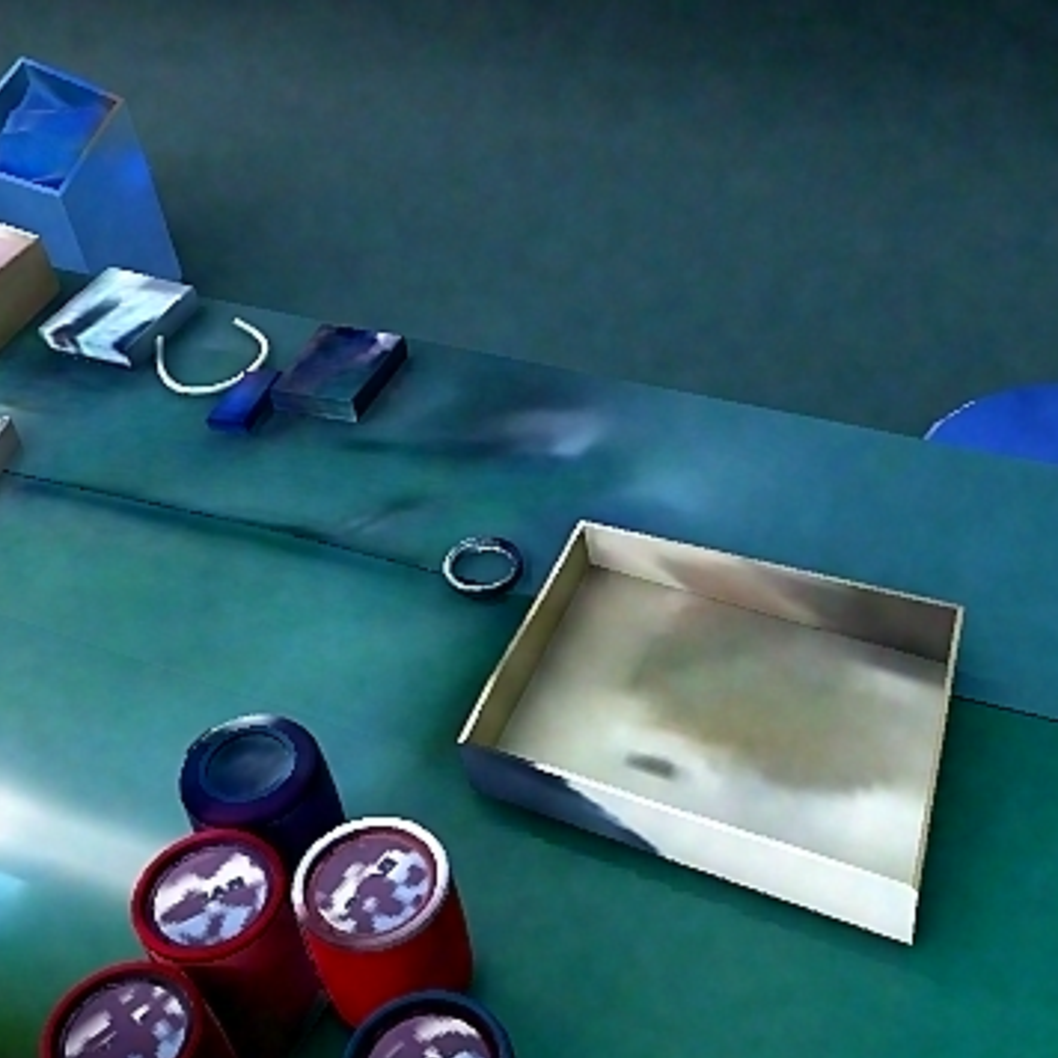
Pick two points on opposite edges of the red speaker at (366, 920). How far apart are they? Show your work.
Actual span ≈ 7.4 cm
Opposite edges: (303, 940), (457, 893)
Span in pixels = √((457 - 303)² + (940 - 893)²) = 161 px
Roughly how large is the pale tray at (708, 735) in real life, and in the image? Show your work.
Actual span ≈ 25.3 cm
Opposite edges: (492, 674), (938, 775)
Span in pixels = √((938 - 492)² + (775 - 674)²) = 457 px
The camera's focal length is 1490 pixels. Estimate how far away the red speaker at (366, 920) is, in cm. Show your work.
Depth = focal length · actual span / span in pixels = 1490 · 7.4 / 161 = 68.5 cm
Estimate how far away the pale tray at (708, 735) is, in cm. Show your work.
Depth = focal length · actual span / span in pixels = 1490 · 25.3 / 457 = 82.5 cm
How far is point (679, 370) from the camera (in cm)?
231.6
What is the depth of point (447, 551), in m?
0.974
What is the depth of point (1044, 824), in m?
0.777
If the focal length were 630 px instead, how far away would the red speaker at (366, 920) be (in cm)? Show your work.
Depth = focal length · actual span / span in pixels = 630 · 7.4 / 161 = 29.0 cm
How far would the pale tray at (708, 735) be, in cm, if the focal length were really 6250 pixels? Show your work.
Depth = focal length · actual span / span in pixels = 6250 · 25.3 / 457 = 346.0 cm
